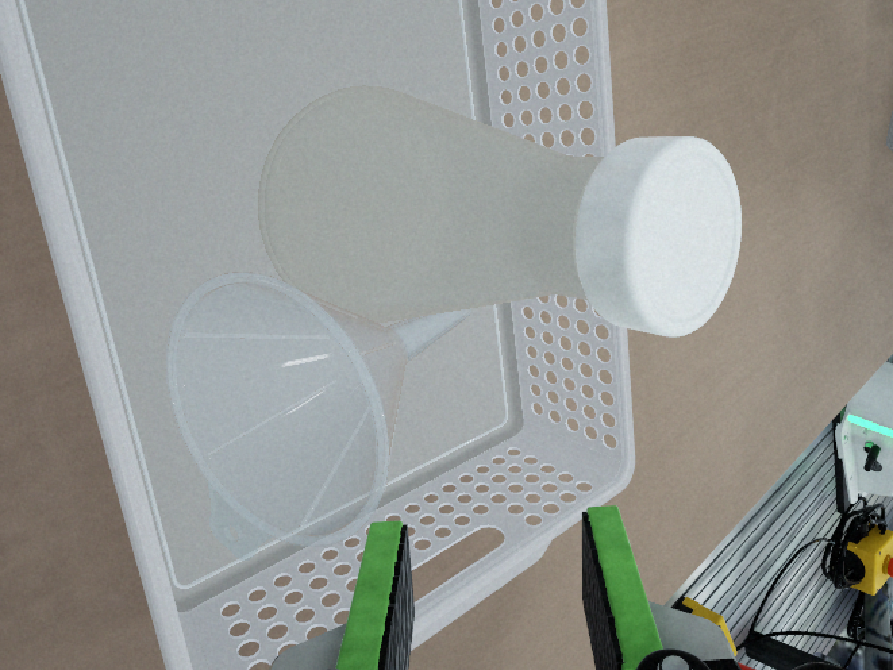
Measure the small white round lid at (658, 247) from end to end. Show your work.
True size: about 5.2 cm
Edge pixels: (658, 136), (658, 334)
Size in the image = 334 - 136 = 198 px
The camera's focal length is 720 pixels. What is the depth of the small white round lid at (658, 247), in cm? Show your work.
Depth = focal length * true size / size in the image = 720 * 5.2 / 198 = 18.9 cm
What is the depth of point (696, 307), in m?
0.202
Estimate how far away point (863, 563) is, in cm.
107.2
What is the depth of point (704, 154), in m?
0.194
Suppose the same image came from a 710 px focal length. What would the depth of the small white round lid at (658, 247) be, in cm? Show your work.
Depth = focal length * true size / size in the image = 710 * 5.2 / 198 = 18.6 cm
